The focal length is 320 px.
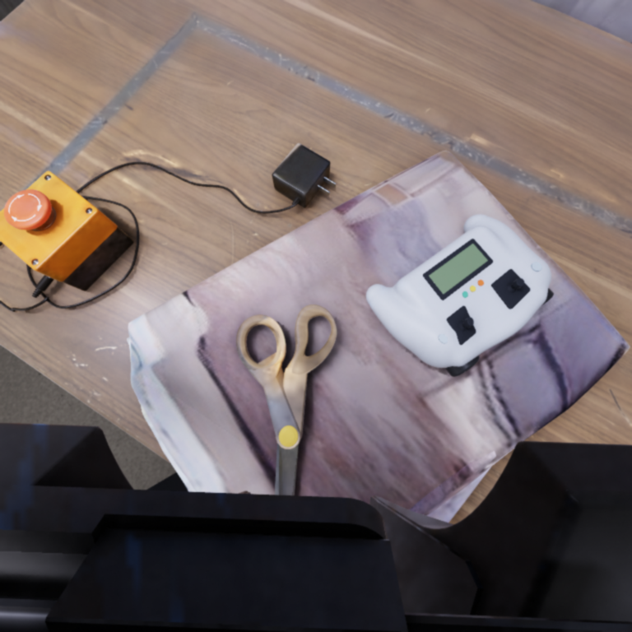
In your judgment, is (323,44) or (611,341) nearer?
(611,341)

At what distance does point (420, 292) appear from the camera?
0.27 m

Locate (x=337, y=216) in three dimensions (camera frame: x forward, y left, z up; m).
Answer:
(0.329, -0.022, 0.102)

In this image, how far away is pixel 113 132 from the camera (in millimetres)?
391

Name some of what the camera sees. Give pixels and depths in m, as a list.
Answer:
- scissors [278,386]: 0.272 m
- white controller [493,295]: 0.268 m
- orange button box [47,229]: 0.289 m

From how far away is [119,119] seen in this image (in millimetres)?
395

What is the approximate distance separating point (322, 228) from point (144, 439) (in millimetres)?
271

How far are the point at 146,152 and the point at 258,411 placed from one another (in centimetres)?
33.5

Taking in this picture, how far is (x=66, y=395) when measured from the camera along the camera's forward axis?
1.16m

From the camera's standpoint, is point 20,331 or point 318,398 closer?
point 318,398

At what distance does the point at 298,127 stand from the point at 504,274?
0.29 metres

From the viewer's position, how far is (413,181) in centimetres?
34.2

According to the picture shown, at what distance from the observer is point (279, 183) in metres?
0.35

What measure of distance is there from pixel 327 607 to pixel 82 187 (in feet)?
1.54

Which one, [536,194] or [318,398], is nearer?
[318,398]

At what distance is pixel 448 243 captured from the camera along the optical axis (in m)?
0.32

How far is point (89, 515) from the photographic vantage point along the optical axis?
3.2 cm

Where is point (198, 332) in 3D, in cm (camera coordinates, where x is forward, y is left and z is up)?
(29.5, 10.8, -1.5)
